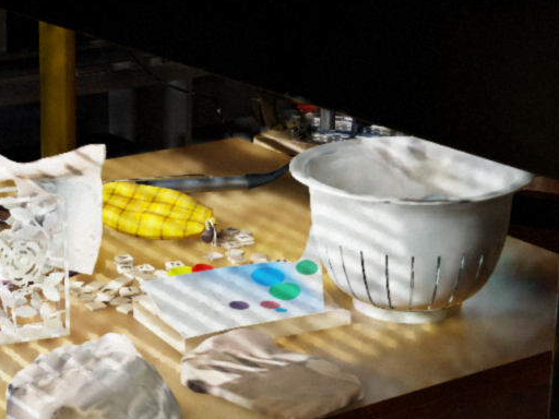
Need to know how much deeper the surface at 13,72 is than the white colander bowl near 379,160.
5.7 feet

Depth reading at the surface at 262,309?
5.7 feet

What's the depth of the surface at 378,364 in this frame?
5.5 feet

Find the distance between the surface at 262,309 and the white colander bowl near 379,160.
0.9 feet

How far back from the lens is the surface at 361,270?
5.7 feet

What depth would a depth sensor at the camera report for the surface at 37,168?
5.5 feet

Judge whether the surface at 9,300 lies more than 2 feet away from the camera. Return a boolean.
True

